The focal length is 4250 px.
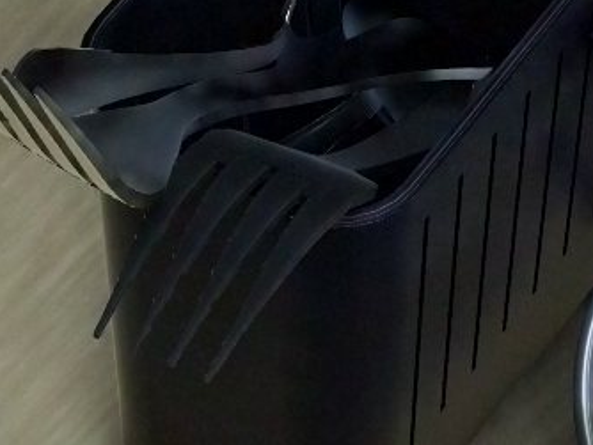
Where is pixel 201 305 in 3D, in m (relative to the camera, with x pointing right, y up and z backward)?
(-0.014, -0.012, -0.631)

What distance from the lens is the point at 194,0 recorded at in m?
0.700

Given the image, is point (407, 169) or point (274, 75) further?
point (407, 169)

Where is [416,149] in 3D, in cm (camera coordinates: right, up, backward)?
(2.0, 1.2, -70.2)

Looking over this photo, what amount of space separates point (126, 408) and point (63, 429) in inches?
0.91

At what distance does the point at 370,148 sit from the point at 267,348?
3.7 centimetres

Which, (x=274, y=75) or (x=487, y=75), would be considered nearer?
(x=274, y=75)

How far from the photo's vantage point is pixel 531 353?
764 mm

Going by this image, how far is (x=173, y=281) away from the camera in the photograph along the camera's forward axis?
2.080ft

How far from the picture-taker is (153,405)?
0.732 m

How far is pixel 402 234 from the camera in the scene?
66.4 centimetres

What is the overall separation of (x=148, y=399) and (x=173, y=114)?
87mm

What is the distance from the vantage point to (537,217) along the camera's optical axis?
28.52 inches

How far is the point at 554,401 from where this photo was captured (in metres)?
0.767

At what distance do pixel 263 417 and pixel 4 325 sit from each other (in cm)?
8.1

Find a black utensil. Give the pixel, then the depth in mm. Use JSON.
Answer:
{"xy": [302, 181], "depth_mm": 649}

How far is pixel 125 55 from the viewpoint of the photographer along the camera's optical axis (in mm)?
651
